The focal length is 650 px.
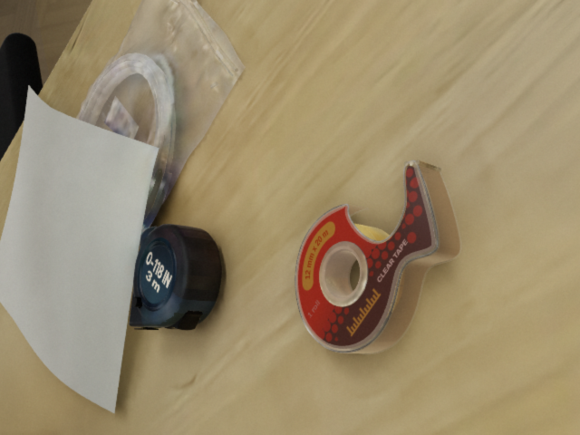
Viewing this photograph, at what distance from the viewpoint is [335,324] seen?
28.7cm

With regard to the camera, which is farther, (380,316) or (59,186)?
(59,186)

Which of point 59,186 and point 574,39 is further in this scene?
point 59,186

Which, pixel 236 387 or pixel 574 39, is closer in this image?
pixel 574 39

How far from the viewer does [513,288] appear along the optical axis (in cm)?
24.4

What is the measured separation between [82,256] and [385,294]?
264mm

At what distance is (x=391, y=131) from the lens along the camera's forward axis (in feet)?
0.986

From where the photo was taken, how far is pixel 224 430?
0.359 meters

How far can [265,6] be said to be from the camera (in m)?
0.387

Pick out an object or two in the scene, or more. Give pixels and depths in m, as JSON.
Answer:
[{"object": "tape measure", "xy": [192, 282], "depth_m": 0.360}, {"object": "tape dispenser", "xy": [400, 267], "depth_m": 0.264}]

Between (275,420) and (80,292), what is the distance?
204 millimetres

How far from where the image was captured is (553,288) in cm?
23.2

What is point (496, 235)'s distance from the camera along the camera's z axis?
0.829 feet

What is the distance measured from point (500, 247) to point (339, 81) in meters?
0.128

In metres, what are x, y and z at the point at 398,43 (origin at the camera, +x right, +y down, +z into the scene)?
(0.051, -0.082, 0.305)

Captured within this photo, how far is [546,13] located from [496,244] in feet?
0.303

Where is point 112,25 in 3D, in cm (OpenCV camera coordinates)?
(-14.5, -15.7, 53.9)

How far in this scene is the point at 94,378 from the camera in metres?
0.454
